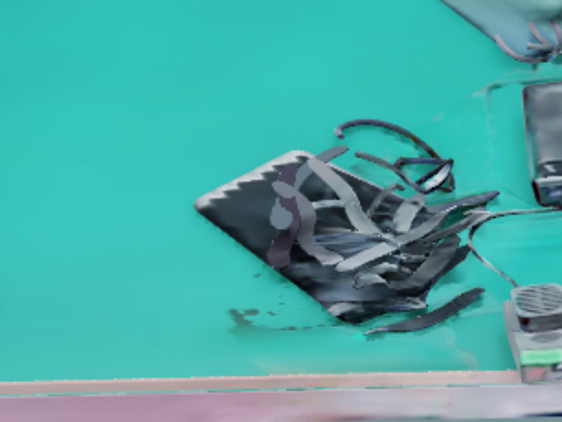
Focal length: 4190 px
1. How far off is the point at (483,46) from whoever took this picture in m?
3.62 metres
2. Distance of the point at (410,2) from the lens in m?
3.69 metres
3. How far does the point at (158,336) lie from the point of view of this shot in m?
3.30 metres
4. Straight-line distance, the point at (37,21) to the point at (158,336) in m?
0.52 metres
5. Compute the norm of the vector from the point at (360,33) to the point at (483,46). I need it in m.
0.11 metres
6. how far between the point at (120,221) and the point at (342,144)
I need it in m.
0.21 metres
